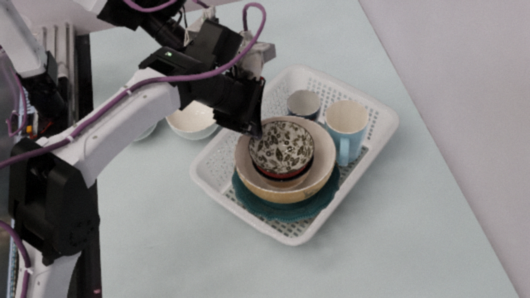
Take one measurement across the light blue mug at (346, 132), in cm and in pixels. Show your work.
Real size: about 12.8 cm
Endpoints: (346, 99), (346, 165)
Size in pixels = 165 - 99 = 66 px
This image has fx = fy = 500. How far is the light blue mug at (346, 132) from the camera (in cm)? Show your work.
Distance from the camera = focal length * real size / size in pixels = 500 * 12.8 / 66 = 97.0 cm
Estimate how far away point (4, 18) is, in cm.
90.2
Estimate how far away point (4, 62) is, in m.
1.27
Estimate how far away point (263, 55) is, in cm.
82.9
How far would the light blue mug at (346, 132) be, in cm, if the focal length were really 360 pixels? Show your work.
Distance from the camera = focal length * real size / size in pixels = 360 * 12.8 / 66 = 69.8 cm
